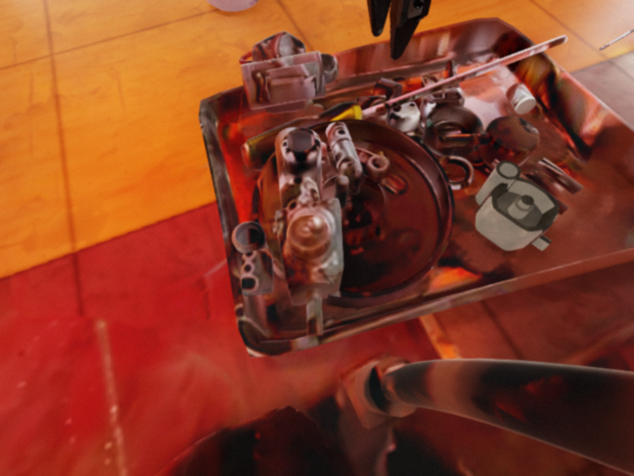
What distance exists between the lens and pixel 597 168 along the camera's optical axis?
30.1cm

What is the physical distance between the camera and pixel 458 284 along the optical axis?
0.845 ft

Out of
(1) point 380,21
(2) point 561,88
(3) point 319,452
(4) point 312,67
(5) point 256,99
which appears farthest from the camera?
(2) point 561,88

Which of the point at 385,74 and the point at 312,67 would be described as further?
the point at 385,74

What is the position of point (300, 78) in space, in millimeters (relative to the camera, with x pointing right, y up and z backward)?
(-13, 126, -268)

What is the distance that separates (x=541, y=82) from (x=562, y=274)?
0.216 meters

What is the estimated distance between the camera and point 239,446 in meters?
0.194

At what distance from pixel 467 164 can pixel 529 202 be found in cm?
6.3

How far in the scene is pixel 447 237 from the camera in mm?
244

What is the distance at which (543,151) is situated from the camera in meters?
0.312

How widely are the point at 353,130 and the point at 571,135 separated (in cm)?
20.7

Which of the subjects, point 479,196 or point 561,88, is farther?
point 561,88

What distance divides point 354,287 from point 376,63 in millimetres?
253

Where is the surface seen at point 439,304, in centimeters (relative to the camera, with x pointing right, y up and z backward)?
(8.1, -4.4, -22.3)

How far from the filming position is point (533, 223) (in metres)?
0.251

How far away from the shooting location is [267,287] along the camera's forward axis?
205 mm

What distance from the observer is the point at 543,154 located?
1.019ft
